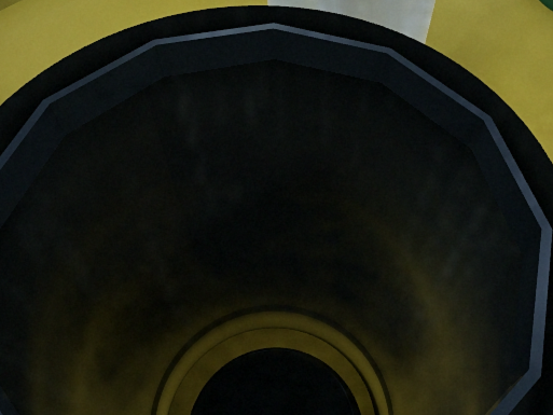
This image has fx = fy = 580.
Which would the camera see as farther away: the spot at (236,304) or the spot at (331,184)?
spot at (236,304)

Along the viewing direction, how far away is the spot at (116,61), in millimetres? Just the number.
96

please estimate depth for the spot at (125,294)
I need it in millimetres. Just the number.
143

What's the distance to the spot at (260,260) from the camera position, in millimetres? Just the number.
170

